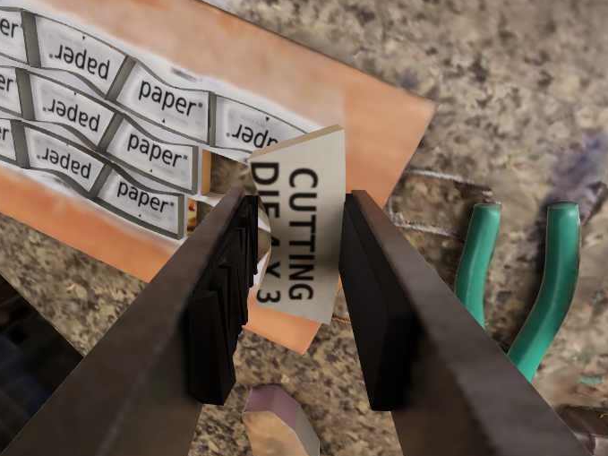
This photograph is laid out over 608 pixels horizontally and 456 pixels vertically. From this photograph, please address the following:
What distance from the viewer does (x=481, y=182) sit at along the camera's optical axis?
6.28 inches

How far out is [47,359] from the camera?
1.14 m

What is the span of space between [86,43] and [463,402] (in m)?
0.21

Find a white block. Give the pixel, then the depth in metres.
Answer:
(299,170), 0.071 metres

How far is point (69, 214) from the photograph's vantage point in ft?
0.60

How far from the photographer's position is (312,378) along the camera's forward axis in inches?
8.21

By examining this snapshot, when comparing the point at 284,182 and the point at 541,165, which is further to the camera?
the point at 541,165

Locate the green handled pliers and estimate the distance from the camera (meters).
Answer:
(527, 339), 0.168 meters

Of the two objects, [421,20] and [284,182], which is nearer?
[284,182]

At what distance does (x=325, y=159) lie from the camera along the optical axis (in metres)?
0.07

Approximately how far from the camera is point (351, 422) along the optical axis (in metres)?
0.21

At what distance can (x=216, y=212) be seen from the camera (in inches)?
2.51

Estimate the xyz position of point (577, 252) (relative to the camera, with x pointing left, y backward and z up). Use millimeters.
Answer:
(-131, -151, -12)

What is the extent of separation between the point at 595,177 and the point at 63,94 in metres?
0.28

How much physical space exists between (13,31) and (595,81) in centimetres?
28.6

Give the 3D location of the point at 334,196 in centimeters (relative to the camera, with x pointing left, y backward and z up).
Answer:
(-0.7, -7.4, 0.8)

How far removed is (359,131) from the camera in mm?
148

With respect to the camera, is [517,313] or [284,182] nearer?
[284,182]
